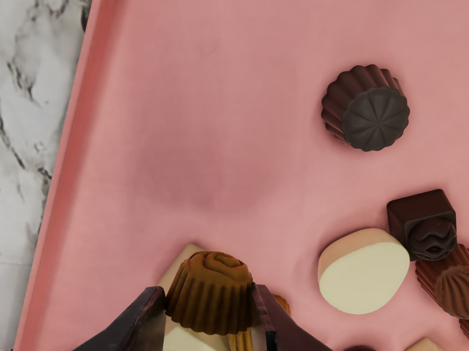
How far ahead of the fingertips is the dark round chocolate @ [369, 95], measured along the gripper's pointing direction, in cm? 4.1 centimeters
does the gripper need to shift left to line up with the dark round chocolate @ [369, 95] no
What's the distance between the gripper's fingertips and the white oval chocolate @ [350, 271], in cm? 6.5 centimeters
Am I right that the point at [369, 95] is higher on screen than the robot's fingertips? yes
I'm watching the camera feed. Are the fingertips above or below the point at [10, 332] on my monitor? above
